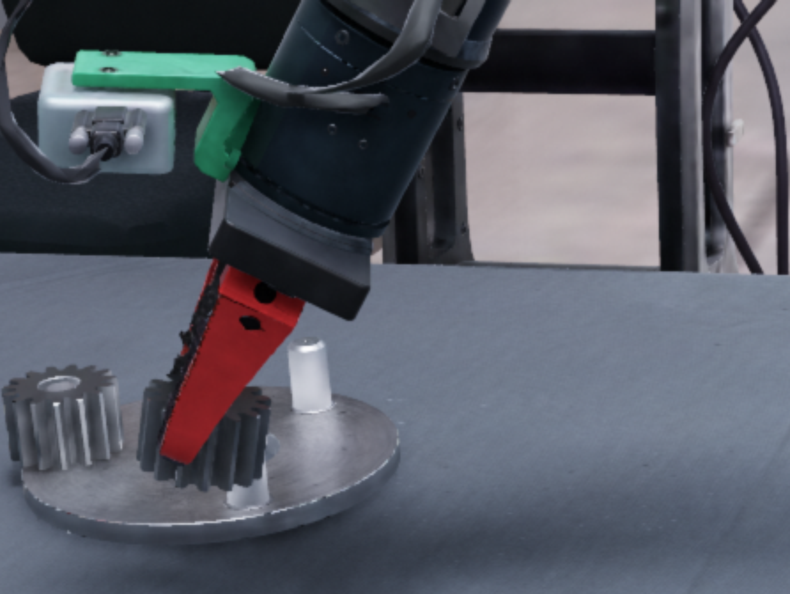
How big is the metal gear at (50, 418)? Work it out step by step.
True size ≈ 4.2 cm
Endpoints: (5, 424), (120, 410)
Size in pixels = √((120 − 5)² + (424 − 410)²) = 116 px
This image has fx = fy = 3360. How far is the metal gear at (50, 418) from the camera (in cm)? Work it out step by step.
Depth = focal length × true size / size in pixels = 3360 × 4.2 / 116 = 121.7 cm
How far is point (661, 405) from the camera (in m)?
1.247
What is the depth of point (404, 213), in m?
1.718
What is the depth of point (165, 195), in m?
2.792
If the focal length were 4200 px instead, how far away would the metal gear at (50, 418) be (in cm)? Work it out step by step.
Depth = focal length × true size / size in pixels = 4200 × 4.2 / 116 = 152.1 cm
